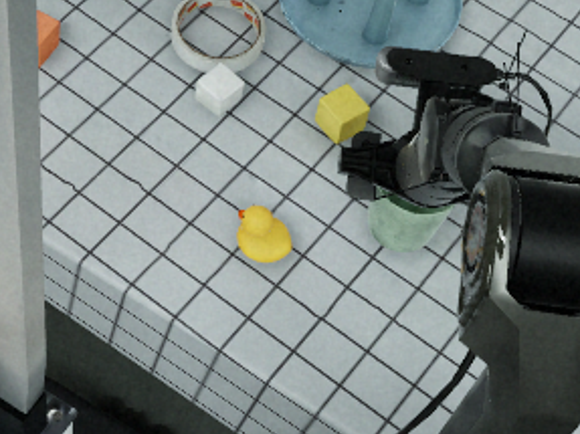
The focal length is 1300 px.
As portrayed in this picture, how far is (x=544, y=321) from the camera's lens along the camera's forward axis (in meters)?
0.622

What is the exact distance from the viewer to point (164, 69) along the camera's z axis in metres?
1.217

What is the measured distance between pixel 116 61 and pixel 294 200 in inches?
8.65

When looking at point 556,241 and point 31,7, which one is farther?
point 556,241

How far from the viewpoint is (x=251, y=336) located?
1086 mm

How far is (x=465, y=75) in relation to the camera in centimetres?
100.0

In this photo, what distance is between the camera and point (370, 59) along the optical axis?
4.106 feet

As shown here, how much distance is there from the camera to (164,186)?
1.150 m

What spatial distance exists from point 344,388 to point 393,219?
14.5 centimetres

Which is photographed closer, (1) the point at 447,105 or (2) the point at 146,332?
(1) the point at 447,105

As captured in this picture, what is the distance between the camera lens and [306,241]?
3.743ft

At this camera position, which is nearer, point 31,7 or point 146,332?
point 31,7

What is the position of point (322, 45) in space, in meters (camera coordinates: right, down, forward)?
(0.031, -0.165, 1.253)

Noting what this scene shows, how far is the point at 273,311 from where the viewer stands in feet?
3.612

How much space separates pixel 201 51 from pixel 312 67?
4.21 inches

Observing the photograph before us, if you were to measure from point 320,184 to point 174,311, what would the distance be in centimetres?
18.5

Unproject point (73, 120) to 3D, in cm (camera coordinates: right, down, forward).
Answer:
(-19.7, -8.8, 117.4)

